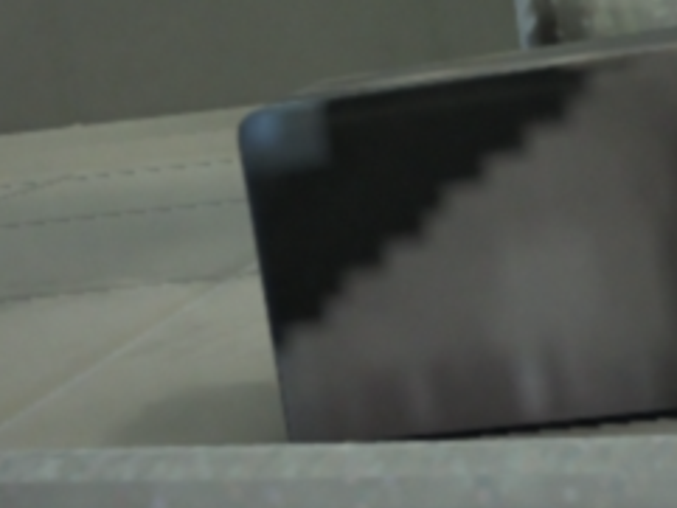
Query: distance camera the small dark box at <470, 172>
Report lengths in cm. Round it.
Result: 15 centimetres
Query: Estimate the real-world distance between point <248, 141> and the small dark box at <470, 172>. Report lengths in cm. Round it.
Result: 2 centimetres
Query: What's the straight distance from point <639, 270> over to point <327, 228>, in cm? Round it.
Result: 3 centimetres
Query: distance from camera to point <293, 220>, in cm? Round it.
Result: 16 centimetres
